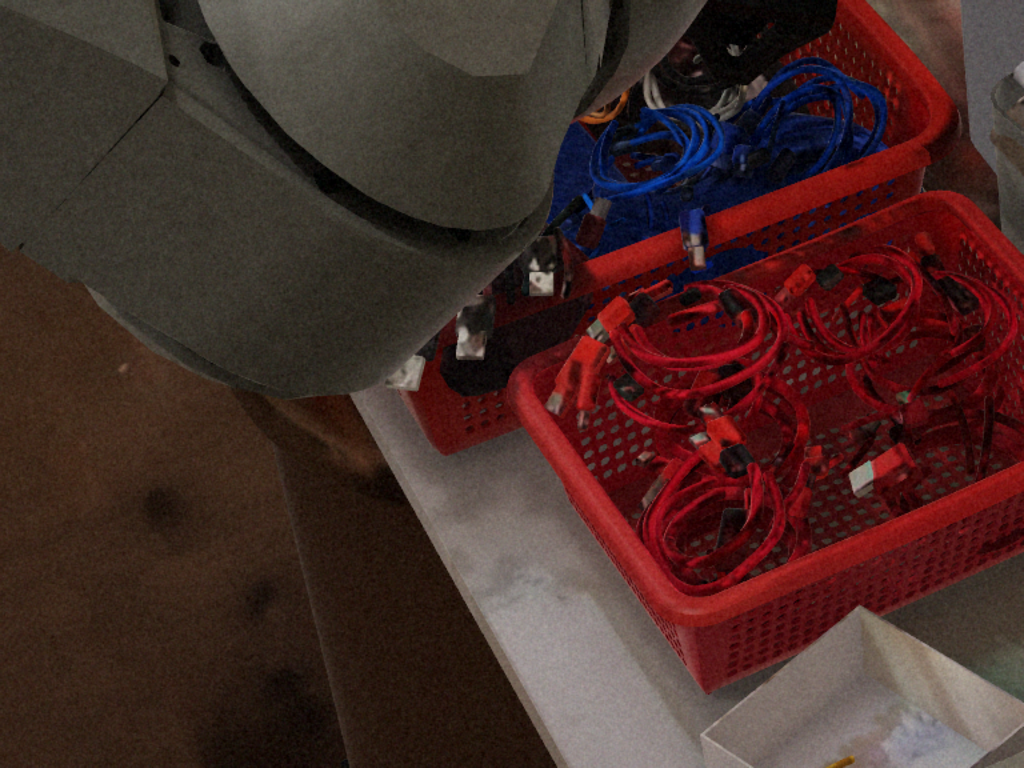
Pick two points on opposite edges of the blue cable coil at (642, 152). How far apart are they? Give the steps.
True size ≈ 5.9 cm
Edge pixels: (589, 162), (725, 137)
Apparent size = √((725 - 589)² + (162 - 137)²) = 138 px
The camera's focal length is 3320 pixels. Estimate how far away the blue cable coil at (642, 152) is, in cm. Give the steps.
Depth = focal length · true size / apparent size = 3320 · 5.9 / 138 = 141.9 cm
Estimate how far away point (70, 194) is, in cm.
74.2
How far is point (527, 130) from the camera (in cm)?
76.8
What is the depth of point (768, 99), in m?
1.44
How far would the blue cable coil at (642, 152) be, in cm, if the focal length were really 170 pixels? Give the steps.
Depth = focal length · true size / apparent size = 170 · 5.9 / 138 = 7.3 cm
